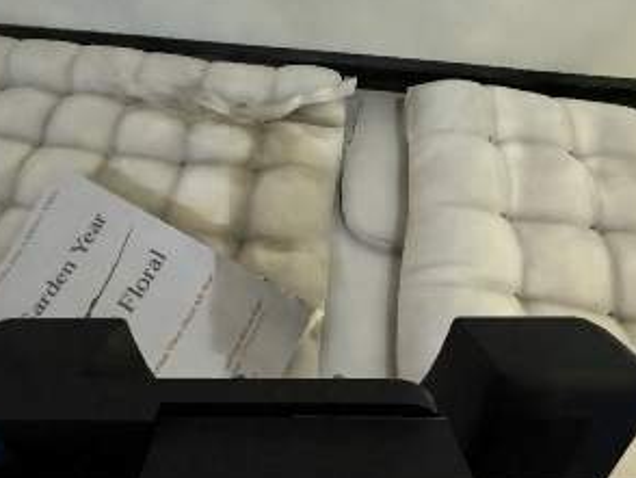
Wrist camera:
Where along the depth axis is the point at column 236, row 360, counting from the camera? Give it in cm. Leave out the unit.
20.1

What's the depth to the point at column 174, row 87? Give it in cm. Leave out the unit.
29.8

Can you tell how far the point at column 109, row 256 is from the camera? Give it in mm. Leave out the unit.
215

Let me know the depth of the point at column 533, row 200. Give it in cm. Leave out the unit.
29.5

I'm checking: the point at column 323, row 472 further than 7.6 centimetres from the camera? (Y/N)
N

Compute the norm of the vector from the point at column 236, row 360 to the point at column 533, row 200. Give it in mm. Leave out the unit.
261

